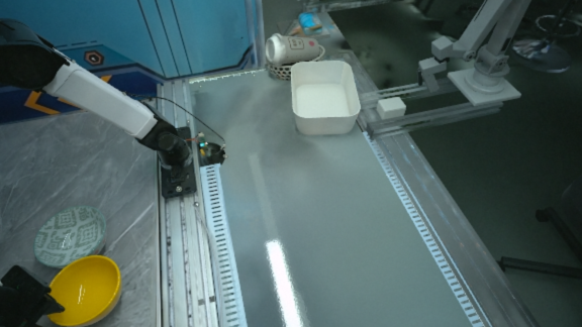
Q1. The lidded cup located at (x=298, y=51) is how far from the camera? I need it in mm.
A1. 942 millimeters

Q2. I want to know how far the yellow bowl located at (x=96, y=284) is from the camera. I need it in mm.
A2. 628 millimeters

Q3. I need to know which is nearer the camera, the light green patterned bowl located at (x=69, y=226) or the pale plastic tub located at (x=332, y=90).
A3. The light green patterned bowl

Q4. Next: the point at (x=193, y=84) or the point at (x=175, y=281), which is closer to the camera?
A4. The point at (x=175, y=281)

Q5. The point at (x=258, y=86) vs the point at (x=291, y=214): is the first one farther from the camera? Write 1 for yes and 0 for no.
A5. 1

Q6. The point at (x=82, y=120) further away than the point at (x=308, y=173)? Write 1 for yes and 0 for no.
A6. 1

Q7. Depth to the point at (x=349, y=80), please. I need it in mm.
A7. 937 millimeters

